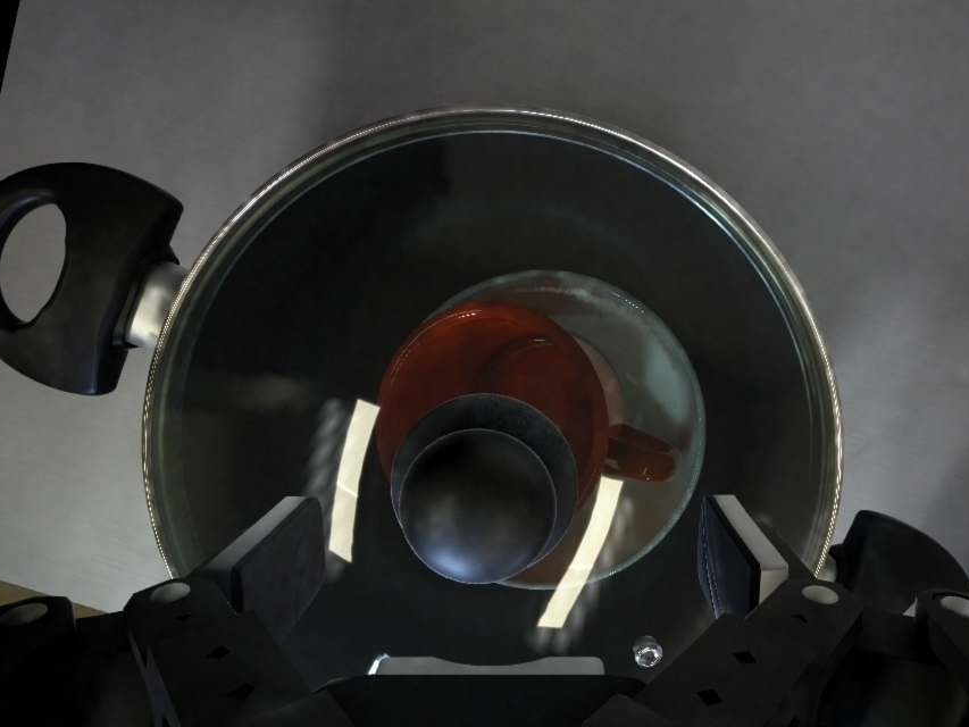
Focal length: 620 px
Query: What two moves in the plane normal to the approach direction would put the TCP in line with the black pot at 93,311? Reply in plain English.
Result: 14.9 centimeters to the left and 4.5 centimeters up in the tool frame.
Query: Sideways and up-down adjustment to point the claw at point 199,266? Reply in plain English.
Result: Translate 11.0 centimeters to the left and 6.1 centimeters up.
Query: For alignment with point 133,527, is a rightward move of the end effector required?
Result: No
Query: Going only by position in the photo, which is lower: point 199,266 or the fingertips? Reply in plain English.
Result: The fingertips are lower in the photo.
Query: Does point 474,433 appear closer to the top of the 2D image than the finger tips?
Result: Yes.
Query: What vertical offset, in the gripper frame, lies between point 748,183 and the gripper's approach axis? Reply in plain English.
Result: Approximately 10.2 centimeters up.
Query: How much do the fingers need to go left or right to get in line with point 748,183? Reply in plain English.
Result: From here, 11.0 centimeters to the right.
